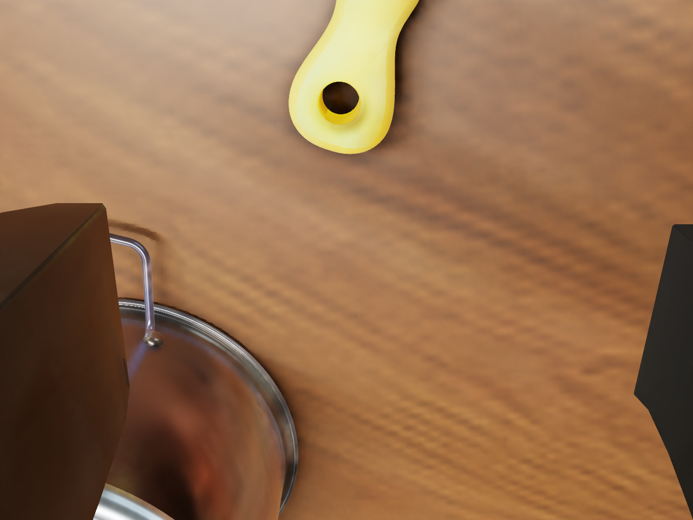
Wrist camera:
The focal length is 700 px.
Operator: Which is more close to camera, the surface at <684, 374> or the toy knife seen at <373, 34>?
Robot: Going with the surface at <684, 374>.
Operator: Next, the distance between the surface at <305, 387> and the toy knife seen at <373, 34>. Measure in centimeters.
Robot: The distance is about 9.9 cm.
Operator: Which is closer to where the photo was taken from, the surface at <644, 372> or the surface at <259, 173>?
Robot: The surface at <644, 372> is in front.
